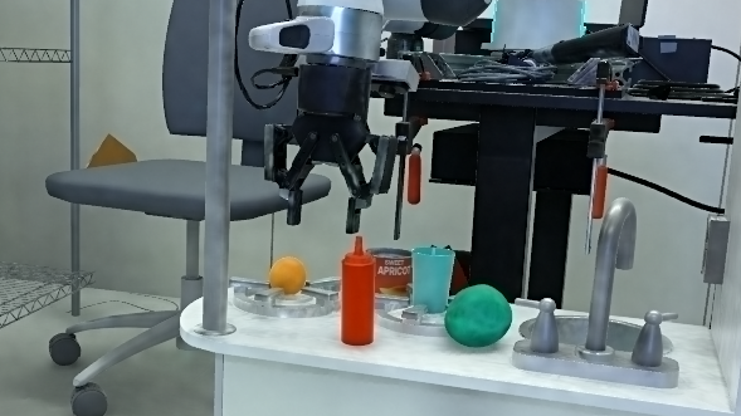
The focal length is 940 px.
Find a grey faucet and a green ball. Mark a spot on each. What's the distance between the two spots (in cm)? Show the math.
Grey faucet: at (617, 231), depth ≈ 88.9 cm
Green ball: at (472, 312), depth ≈ 95.2 cm
Difference in the image plane ≈ 15.2 cm
Depth difference = 95.2 − 88.9 = 6.3 cm
Total distance = √(difference in the image plane² + depth difference²) = √(15.2² + 6.3²) = 16.5 cm
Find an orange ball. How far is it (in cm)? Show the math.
Location: (289, 282)
Edges: (288, 257), (288, 295)
Span in the image = 295 − 257 = 38 px
Actual span ≈ 4.4 cm
Depth = focal length × actual span ÷ span in the image = 940 × 4.4 ÷ 38 = 108.8 cm
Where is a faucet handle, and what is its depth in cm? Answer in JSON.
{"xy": [540, 343], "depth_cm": 91.6}
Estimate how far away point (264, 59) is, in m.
2.21
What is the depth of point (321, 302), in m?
1.07
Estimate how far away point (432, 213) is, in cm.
262.6
